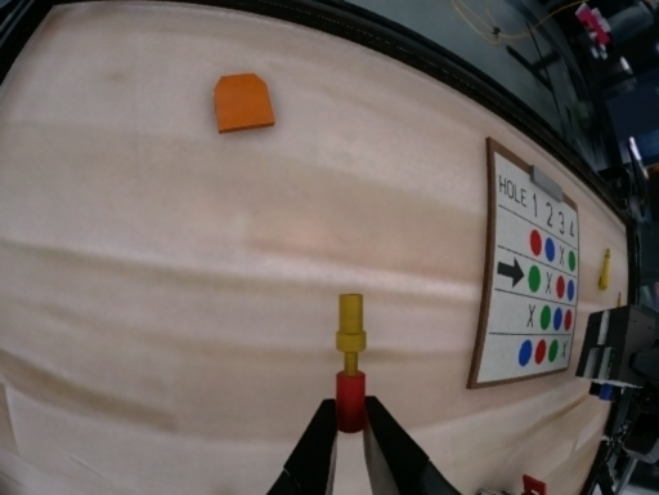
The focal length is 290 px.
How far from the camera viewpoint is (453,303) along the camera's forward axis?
0.166 metres

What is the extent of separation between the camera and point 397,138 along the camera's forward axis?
16.3 centimetres

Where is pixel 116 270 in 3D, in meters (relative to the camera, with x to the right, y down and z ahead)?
(-0.094, 0.010, 0.105)

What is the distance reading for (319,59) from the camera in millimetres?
151

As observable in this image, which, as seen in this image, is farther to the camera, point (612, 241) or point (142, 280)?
point (612, 241)

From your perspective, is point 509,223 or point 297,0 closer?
point 297,0

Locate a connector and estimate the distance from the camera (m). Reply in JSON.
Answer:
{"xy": [352, 306], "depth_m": 0.085}

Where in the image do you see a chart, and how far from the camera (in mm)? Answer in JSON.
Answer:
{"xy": [505, 335], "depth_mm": 176}

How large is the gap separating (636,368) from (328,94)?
281 mm

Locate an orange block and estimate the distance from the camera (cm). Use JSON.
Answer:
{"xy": [241, 93], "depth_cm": 12.7}

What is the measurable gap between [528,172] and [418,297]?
161 mm

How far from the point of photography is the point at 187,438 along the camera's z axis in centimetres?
10.7

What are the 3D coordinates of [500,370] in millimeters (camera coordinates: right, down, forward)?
(122, 88, 172)

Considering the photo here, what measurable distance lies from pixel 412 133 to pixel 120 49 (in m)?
0.185

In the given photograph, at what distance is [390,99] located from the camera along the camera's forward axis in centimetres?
16.5

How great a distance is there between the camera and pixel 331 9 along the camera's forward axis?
0.135 m

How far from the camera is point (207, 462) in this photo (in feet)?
0.355

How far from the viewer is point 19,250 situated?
0.085m

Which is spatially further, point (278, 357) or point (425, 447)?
point (425, 447)

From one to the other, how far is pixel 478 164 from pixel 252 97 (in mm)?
158
